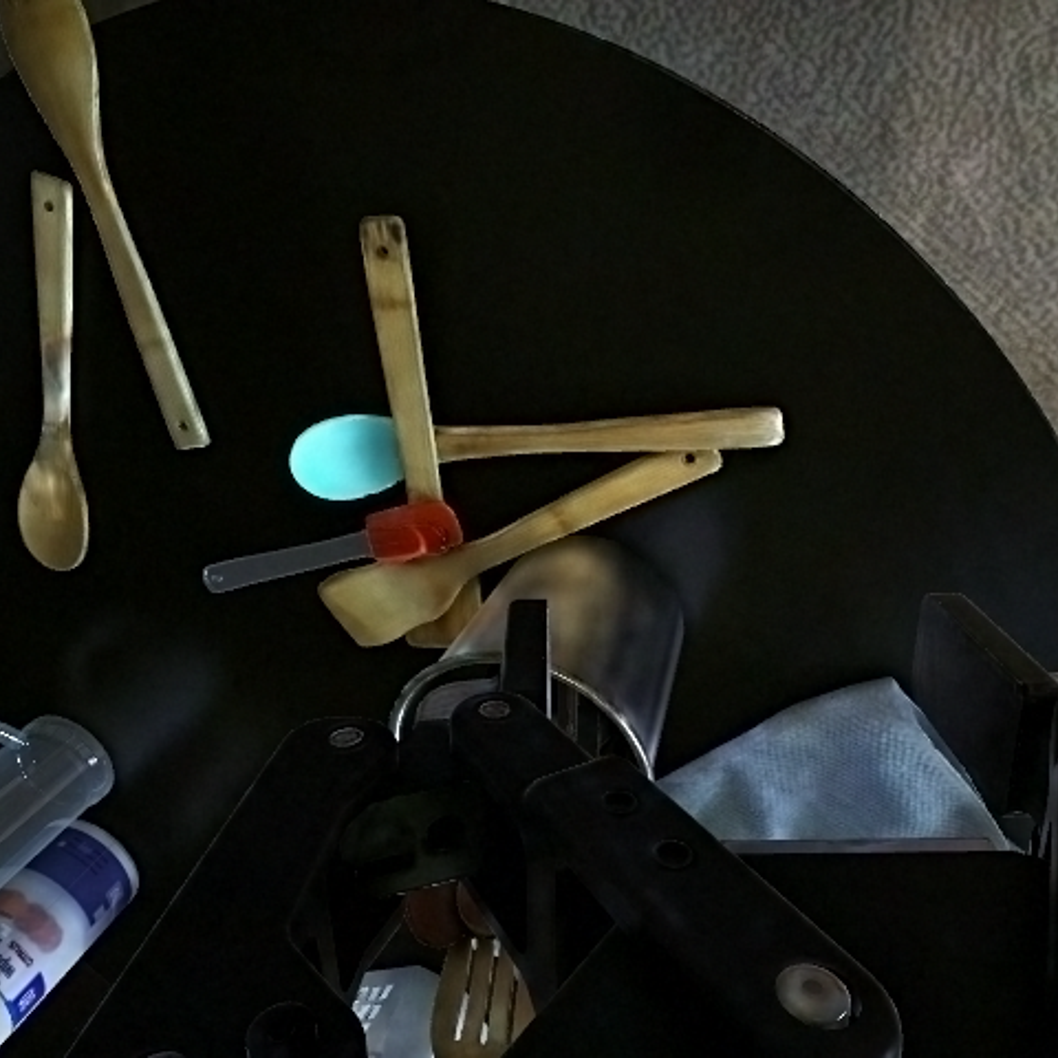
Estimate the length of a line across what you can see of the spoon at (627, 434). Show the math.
Actual size ≈ 21.4 cm
Edge pixels: (434, 446), (782, 425)
Size in the image = √((782 - 434)² + (446 - 425)²) = 349 px
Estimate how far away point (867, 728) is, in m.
0.531
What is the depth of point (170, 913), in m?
0.081
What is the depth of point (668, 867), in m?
0.079
